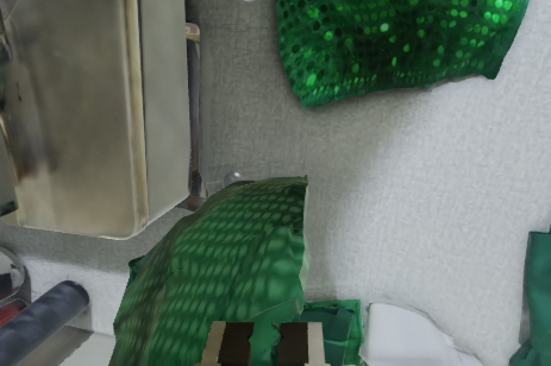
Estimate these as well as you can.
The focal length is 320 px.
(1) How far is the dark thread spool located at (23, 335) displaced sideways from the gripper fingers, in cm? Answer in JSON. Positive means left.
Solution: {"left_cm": 28.1}
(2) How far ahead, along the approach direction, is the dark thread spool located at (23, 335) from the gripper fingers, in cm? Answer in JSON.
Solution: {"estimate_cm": 14.9}
